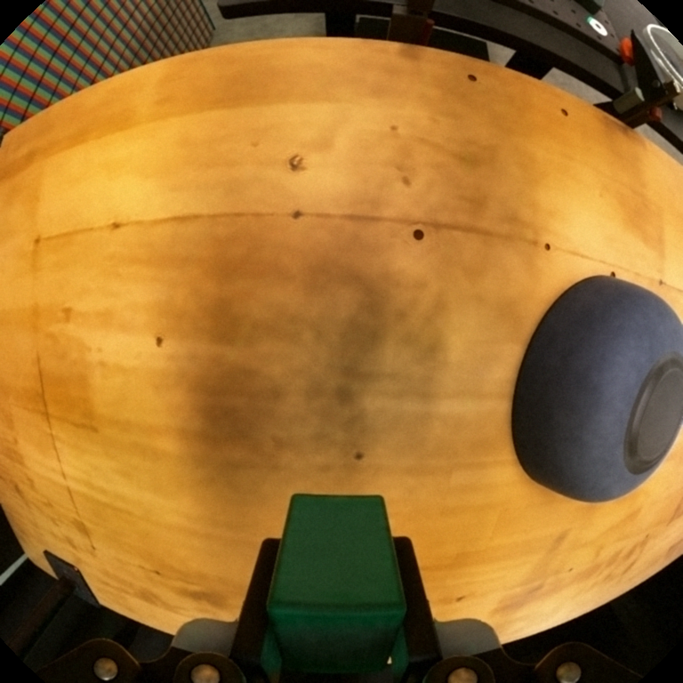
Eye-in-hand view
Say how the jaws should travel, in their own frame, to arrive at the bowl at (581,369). 128mm right, then 35mm up, then 66mm forward
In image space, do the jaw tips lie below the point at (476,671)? no
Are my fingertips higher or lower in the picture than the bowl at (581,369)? lower
